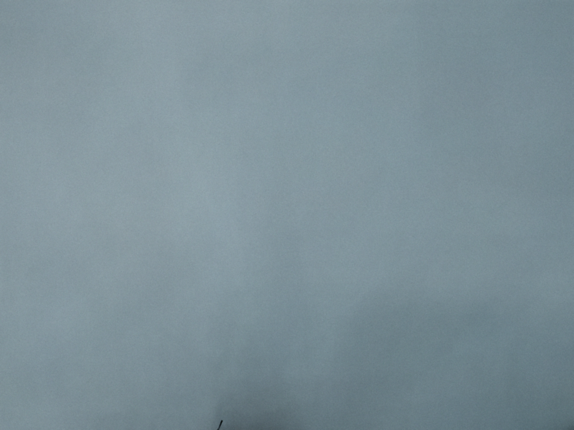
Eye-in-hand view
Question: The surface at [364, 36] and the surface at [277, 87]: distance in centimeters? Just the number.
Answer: 1.3

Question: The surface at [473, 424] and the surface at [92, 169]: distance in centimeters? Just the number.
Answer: 7.0

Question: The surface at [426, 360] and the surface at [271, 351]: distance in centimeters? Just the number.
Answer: 2.4

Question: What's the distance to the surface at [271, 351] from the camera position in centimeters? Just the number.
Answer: 9.2

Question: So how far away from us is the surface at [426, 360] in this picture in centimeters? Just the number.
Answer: 9.2

